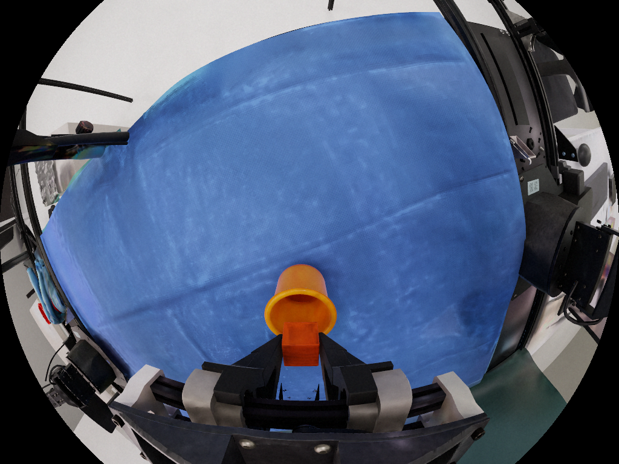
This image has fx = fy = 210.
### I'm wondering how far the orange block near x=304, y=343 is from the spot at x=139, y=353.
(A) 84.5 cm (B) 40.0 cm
B

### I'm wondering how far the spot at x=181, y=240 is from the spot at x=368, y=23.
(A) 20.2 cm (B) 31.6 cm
B

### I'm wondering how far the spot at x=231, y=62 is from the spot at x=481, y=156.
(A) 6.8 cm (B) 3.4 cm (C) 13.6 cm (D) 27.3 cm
D

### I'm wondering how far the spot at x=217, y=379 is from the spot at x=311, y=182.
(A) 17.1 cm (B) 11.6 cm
A

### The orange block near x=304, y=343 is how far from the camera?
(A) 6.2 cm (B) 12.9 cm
B

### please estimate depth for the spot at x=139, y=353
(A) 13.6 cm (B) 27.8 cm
B

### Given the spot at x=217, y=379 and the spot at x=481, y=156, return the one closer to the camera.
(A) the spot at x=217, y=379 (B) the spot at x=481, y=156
A

